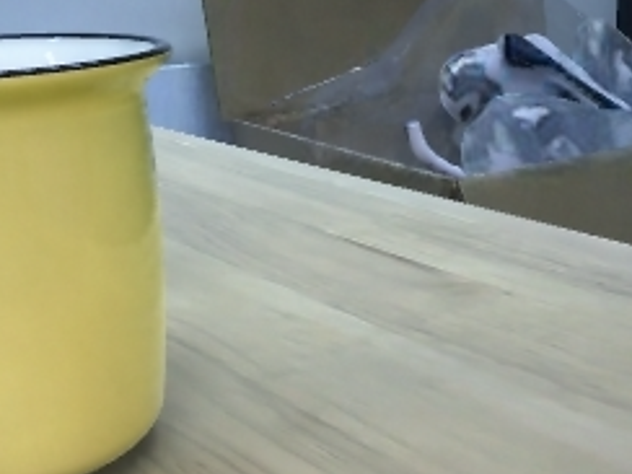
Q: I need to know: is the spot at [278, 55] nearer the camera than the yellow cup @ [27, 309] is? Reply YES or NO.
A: NO
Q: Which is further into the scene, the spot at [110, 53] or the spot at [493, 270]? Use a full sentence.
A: Of the spot at [110, 53] and the spot at [493, 270], the one farther from the camera is the spot at [493, 270].
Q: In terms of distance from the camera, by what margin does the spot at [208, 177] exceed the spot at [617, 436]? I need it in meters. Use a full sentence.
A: In this image, the spot at [208, 177] is behind the spot at [617, 436] by roughly 0.278 m.
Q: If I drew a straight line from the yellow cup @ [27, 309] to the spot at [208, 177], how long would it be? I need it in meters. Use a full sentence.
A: The yellow cup @ [27, 309] and the spot at [208, 177] sit about 0.325 m from each other.
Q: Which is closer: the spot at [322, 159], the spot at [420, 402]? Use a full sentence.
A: When the spot at [322, 159] and the spot at [420, 402] are compared by distance to the camera, the closer is the spot at [420, 402].
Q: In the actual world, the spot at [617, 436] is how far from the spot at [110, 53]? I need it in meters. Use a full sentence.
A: As the crow flies, the spot at [617, 436] to the spot at [110, 53] is 0.142 m.
